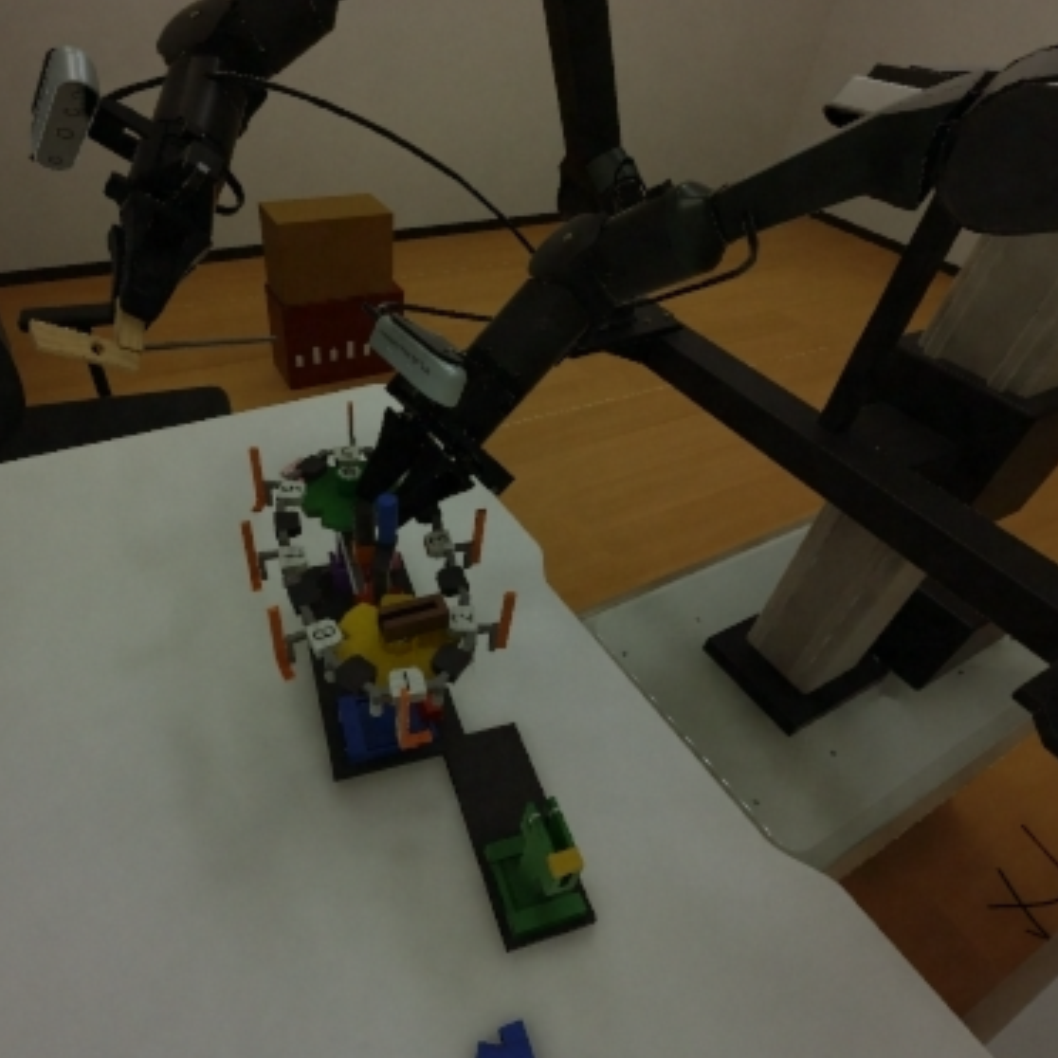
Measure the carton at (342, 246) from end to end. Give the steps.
Physical size ≈ 39.7 cm
Endpoints: (264, 255), (392, 241)
Size in the image = √((392 − 264)² + (255 − 241)²) = 129 px
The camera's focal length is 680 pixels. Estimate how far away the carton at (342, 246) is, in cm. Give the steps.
Distance = focal length × physical size ÷ size in the image = 680 × 39.7 ÷ 129 = 209.3 cm
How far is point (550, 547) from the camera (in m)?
1.85
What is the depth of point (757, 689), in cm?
101.8
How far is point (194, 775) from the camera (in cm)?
54.6
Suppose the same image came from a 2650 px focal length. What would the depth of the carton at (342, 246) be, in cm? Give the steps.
Distance = focal length × physical size ÷ size in the image = 2650 × 39.7 ÷ 129 = 815.5 cm
